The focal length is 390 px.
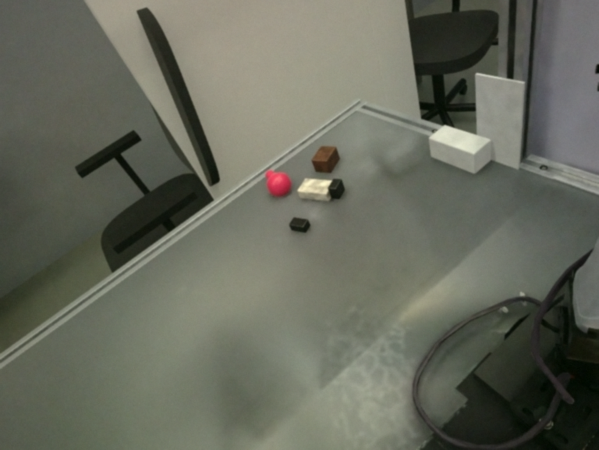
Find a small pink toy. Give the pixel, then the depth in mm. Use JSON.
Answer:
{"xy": [280, 183], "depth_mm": 824}

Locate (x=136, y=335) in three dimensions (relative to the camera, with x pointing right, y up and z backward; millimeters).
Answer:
(-294, -198, -710)

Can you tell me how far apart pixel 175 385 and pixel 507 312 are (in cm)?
49.3

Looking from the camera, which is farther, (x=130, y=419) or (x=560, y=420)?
(x=130, y=419)

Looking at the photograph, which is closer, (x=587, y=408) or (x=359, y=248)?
(x=587, y=408)

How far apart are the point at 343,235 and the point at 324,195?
10.6 cm

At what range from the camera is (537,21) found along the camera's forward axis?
1.756ft

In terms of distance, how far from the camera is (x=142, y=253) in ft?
2.87

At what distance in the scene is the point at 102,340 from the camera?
0.73 metres

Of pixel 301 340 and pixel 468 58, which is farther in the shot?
pixel 468 58

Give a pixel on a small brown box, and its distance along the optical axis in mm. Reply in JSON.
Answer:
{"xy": [320, 158], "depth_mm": 833}

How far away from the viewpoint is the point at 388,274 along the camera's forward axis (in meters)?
0.62

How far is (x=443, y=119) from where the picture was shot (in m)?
1.92

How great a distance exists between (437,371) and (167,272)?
543 millimetres

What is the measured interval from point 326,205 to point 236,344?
0.32 meters

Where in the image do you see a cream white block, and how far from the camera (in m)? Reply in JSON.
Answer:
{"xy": [313, 185], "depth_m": 0.800}

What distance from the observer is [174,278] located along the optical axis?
781mm

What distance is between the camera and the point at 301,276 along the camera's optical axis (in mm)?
678

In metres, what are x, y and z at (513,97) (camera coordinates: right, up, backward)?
(0.325, 0.194, -0.600)

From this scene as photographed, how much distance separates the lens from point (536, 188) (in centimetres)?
64.1
